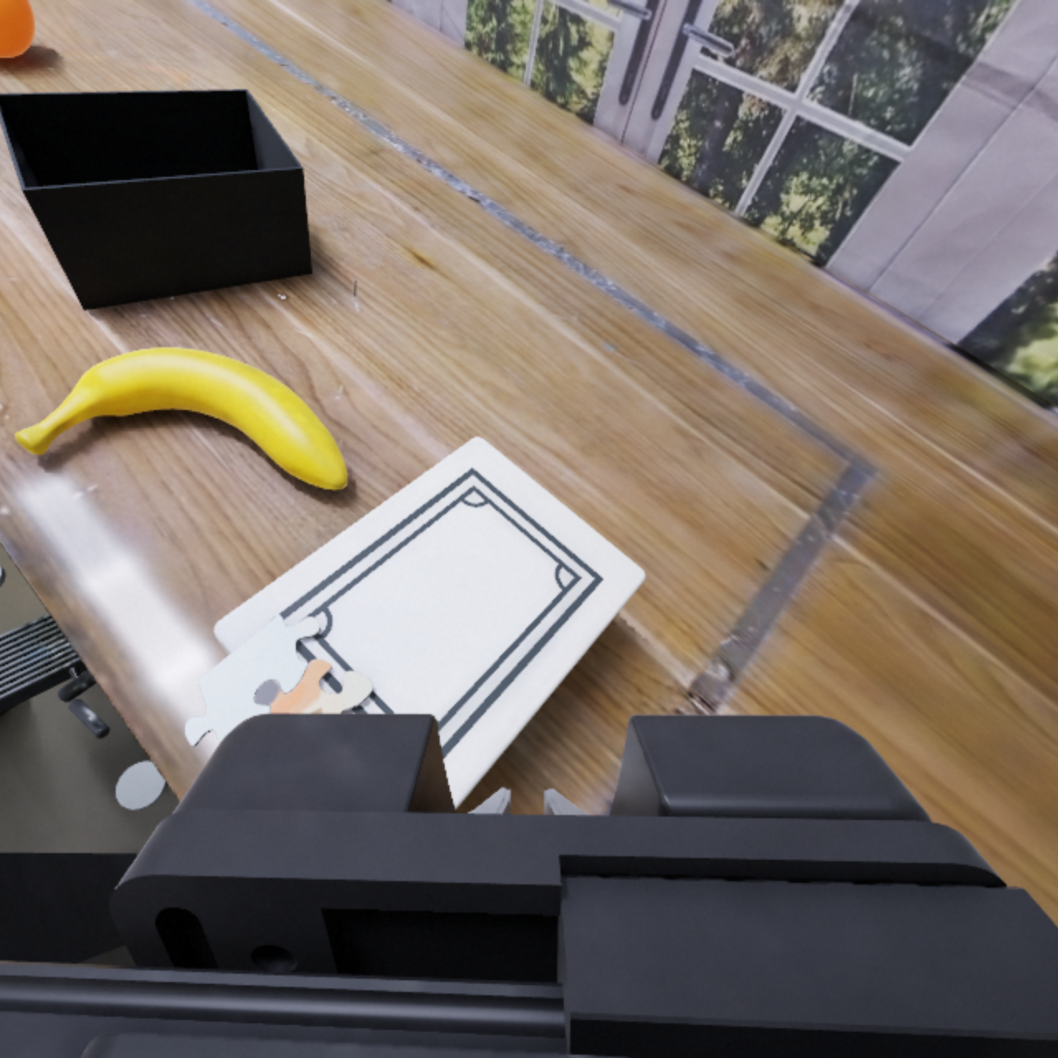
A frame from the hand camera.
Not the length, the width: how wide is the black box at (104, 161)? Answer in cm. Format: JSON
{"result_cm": 16.3}
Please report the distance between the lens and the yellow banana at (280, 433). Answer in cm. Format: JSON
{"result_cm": 29.8}
